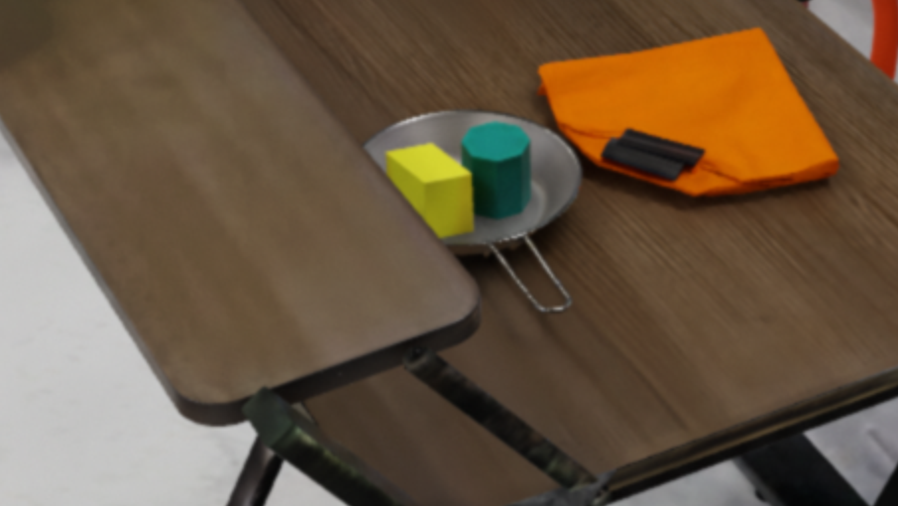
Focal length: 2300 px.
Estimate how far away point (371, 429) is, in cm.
119.7
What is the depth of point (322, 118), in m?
1.179
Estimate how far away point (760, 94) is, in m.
1.394
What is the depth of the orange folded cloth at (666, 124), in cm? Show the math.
Real span ≈ 14.4 cm
Endpoints: (573, 140), (804, 101)
Span in pixels = √((804 - 573)² + (140 - 101)²) = 234 px
Distance = focal length × real span / span in pixels = 2300 × 14.4 / 234 = 141.5 cm
